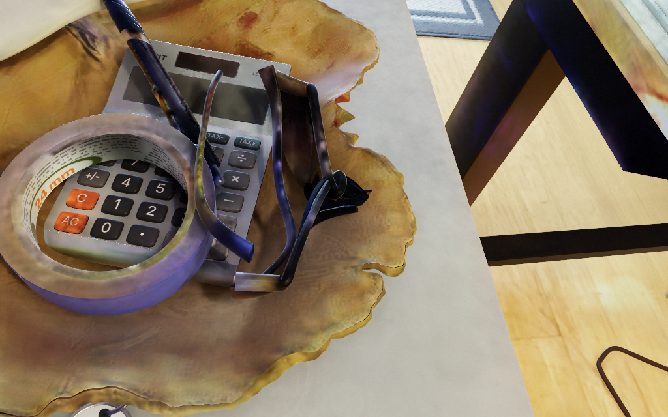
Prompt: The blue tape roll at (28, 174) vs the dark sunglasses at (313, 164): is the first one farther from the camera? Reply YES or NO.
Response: NO

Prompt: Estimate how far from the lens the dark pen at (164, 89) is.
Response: about 0.286 metres

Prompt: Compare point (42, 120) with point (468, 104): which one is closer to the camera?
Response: point (42, 120)

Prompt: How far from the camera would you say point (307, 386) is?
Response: about 0.268 metres

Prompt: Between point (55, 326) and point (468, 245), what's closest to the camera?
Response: point (55, 326)

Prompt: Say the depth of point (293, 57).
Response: about 0.354 metres

